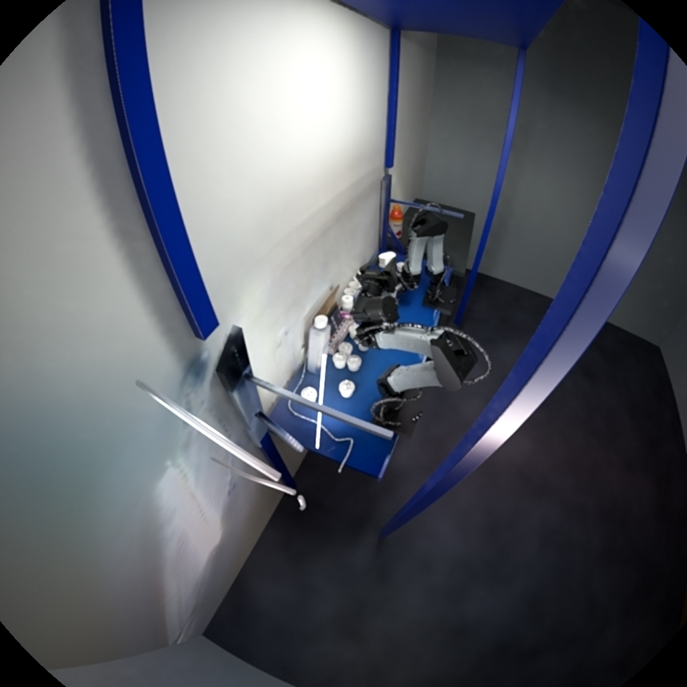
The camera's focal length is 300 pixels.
3D distance between the spot at pixel column 366, row 625 and the translucent plastic bottle @ column 314, row 358 (centimetres):
127.2
the translucent plastic bottle @ column 314, row 358 distance from viewpoint (centimetres):
101.3
closer: the spot at pixel column 366, row 625 or the spot at pixel column 559, row 303:
spot at pixel column 559, row 303
